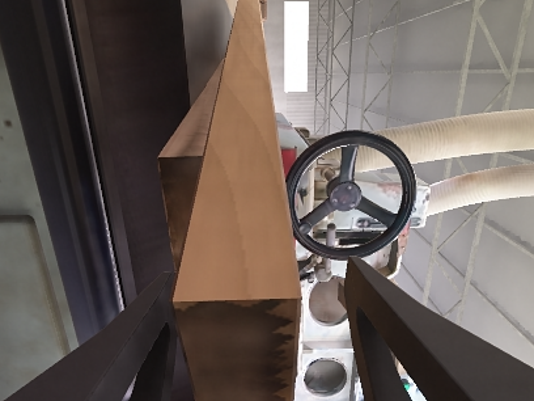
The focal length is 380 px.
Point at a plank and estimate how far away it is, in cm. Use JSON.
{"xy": [238, 171], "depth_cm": 9.6}
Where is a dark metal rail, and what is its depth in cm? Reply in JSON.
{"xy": [77, 227], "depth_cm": 19.3}
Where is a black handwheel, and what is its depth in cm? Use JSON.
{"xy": [346, 188], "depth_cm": 64.2}
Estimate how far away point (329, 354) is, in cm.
104.3
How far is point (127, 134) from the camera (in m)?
0.226
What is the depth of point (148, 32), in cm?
20.5
